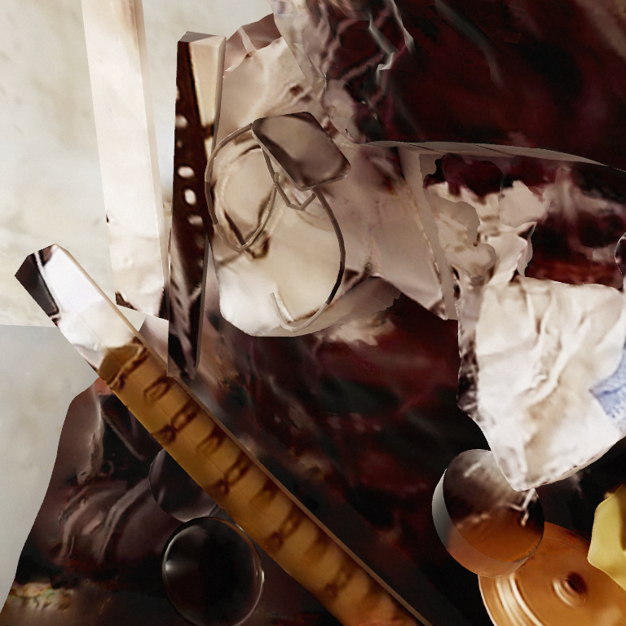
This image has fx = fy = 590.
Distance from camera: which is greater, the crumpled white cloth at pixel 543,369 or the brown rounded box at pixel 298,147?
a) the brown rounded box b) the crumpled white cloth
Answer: b
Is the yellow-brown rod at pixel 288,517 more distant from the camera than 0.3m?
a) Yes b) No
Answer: a
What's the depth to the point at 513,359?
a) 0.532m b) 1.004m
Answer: a
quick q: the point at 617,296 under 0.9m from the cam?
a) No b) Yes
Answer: b
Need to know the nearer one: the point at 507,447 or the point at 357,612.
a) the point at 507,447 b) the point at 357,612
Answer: a
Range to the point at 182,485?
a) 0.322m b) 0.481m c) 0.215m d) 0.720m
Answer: d
